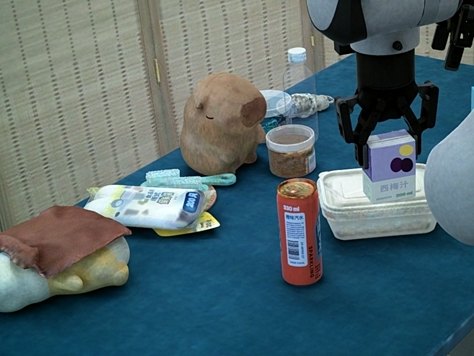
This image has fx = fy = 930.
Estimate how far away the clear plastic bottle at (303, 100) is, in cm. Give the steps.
Real size ≈ 5.7 cm
Edge pixels: (284, 102), (316, 100)
Size in pixels = √((316 − 284)² + (102 − 100)²) = 32 px
Depth = focal length × real size / size in pixels = 930 × 5.7 / 32 = 165.7 cm
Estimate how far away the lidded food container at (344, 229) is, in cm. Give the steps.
Real size ≈ 15.8 cm
Edge pixels: (329, 224), (435, 223)
Size in pixels = √((435 − 329)² + (224 − 223)²) = 106 px
Depth = focal length × real size / size in pixels = 930 × 15.8 / 106 = 138.6 cm
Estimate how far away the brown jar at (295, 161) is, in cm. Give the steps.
Real size ≈ 7.9 cm
Edge pixels: (269, 163), (315, 160)
Size in pixels = √((315 − 269)² + (163 − 160)²) = 46 px
Depth = focal length × real size / size in pixels = 930 × 7.9 / 46 = 159.7 cm
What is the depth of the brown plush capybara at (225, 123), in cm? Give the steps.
Real size ≈ 13.9 cm
Edge pixels: (183, 122), (261, 125)
Size in pixels = √((261 − 183)² + (125 − 122)²) = 78 px
Depth = focal length × real size / size in pixels = 930 × 13.9 / 78 = 165.7 cm
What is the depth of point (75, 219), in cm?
134.5
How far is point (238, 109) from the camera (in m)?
1.53
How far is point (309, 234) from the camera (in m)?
1.25
